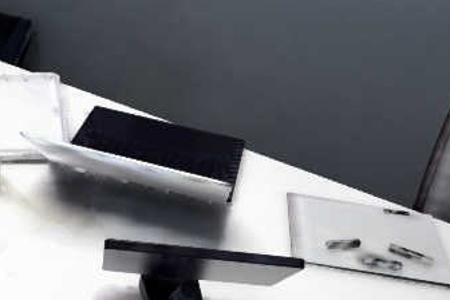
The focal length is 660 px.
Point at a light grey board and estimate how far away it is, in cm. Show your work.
Position in the image: (378, 228)
Edge pixels: (289, 226), (445, 252)
Apparent span = sqrt((445 - 289)**2 + (252 - 226)**2) = 158 px
Physical span ~ 29.2 cm
Distance from the camera = focal length * physical span / apparent span = 660 * 29.2 / 158 = 122.0 cm
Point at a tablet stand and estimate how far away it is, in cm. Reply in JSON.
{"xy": [170, 299], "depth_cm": 94.6}
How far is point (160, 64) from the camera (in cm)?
268.6
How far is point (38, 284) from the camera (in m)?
0.991
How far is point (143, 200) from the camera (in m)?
1.204
